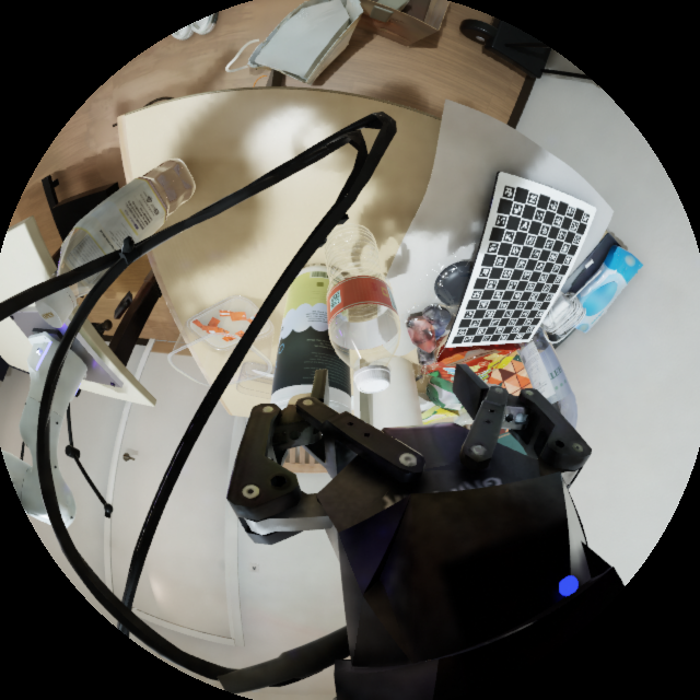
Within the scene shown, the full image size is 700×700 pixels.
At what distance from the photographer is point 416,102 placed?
563 millimetres

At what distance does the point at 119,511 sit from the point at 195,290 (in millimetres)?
1728

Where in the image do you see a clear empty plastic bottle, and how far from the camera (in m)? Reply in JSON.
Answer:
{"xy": [354, 316], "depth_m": 0.195}

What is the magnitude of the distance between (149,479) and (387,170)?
6.041ft

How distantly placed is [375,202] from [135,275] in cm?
161.1

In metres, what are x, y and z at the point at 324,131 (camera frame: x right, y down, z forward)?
(-0.026, -0.220, 0.184)

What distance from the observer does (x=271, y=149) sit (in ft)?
0.636

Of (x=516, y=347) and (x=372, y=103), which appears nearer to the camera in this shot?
(x=372, y=103)

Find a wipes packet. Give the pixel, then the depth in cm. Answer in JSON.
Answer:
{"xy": [605, 282], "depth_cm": 28.9}

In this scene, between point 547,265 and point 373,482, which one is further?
point 547,265

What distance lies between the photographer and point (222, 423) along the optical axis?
140.4 centimetres

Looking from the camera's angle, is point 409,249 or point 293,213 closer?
point 293,213

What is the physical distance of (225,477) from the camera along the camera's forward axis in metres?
1.222

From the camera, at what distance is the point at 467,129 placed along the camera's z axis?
0.561 ft

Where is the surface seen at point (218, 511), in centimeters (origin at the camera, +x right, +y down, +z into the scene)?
(-75.9, 92.9, 109.2)

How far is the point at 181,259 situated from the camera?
0.964ft

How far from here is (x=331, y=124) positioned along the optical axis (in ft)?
0.581

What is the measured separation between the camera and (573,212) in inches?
8.33

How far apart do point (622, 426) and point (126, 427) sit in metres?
2.354
